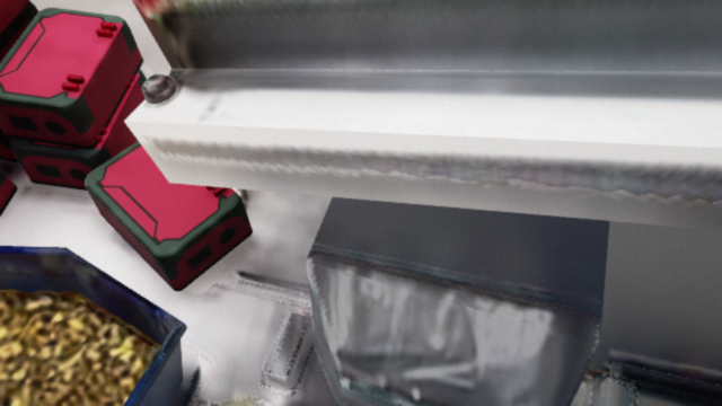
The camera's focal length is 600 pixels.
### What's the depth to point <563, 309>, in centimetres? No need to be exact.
Approximately 31 cm

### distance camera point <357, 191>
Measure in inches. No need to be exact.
Approximately 11 in

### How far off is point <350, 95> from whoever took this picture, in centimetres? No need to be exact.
Approximately 25 cm

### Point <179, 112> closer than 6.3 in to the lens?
No

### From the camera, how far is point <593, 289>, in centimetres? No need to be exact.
Approximately 32 cm

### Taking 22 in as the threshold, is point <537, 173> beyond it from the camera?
No

